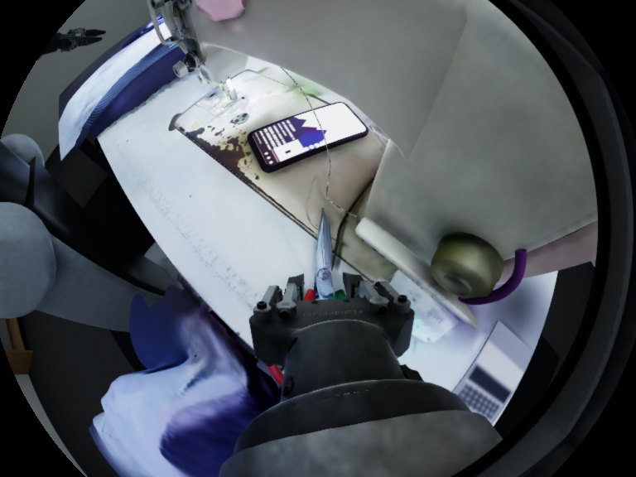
Question: If you measured from the camera, would the dark navy fabric at (136, 93) or the scissors at (325, 272) be closer? Use a full sentence.
Answer: Depth-wise, of the dark navy fabric at (136, 93) and the scissors at (325, 272), the nearer is the scissors.

Question: In this picture, how far from the camera is the flat rectangular printed sheet at (508, 355), in cm? Use a full sentence.
Answer: Relative to the camera, the flat rectangular printed sheet at (508, 355) sits at a depth of 20.7 cm.

Question: Depth of the smartphone at (304, 127) from the viewer, in cm? Use a full sentence.
Answer: The smartphone at (304, 127) lies at roughly 29.2 cm from the camera.

Question: The spot at (222, 301) or the spot at (200, 124), which one's closer? Use a full sentence.
Answer: Of the spot at (200, 124) and the spot at (222, 301), nearest the camera position is the spot at (222, 301).

Question: does the spot at (453, 228) sit closer to the lens than the spot at (219, 286) does
Answer yes or no.
Answer: yes

Question: Camera-to-spot at (111, 120) range, in cm? Use a full sentence.
Answer: The spot at (111, 120) is at a depth of 31.8 cm.

Question: Work out how far the spot at (281, 339) is from the camera's viewpoint. [cm] Use a full sentence.
Answer: The picture puts the spot at (281, 339) at a depth of 10.1 cm.

Question: the depth at the spot at (310, 52), in cm? Use a full sentence.
Answer: The spot at (310, 52) is at a depth of 10.3 cm.

